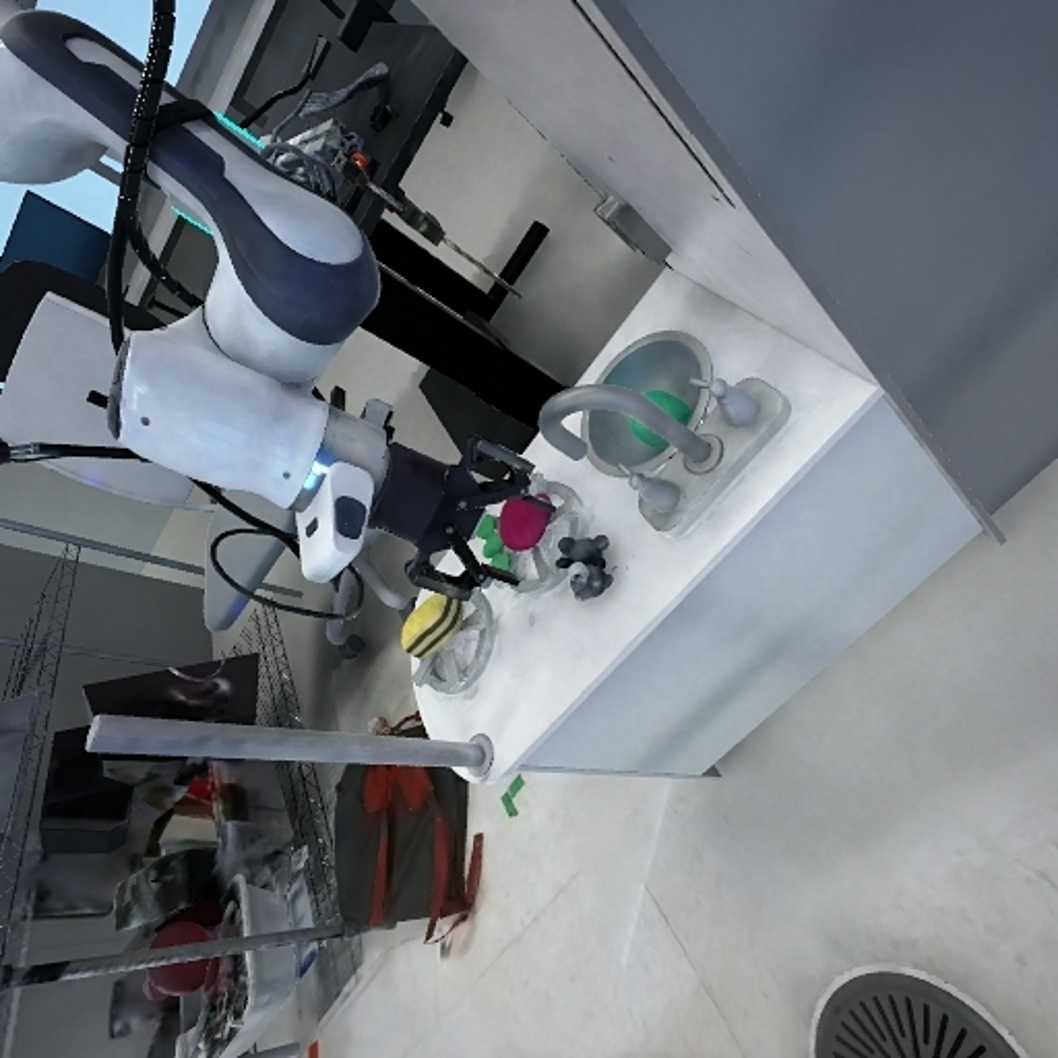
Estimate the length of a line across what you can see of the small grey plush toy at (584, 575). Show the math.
Physical span: about 5.9 cm
Endpoints: (581, 539), (587, 598)
Apparent span = sqrt((587 - 581)^2 + (598 - 539)^2) = 59 px
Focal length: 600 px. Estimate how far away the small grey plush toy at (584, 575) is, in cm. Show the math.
Distance from the camera = focal length * physical span / apparent span = 600 * 5.9 / 59 = 60.0 cm
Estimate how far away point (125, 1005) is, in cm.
152.0
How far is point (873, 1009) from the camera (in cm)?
69.4
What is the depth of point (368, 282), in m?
0.409
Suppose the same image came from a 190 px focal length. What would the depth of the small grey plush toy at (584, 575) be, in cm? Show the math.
Distance from the camera = focal length * physical span / apparent span = 190 * 5.9 / 59 = 19.0 cm
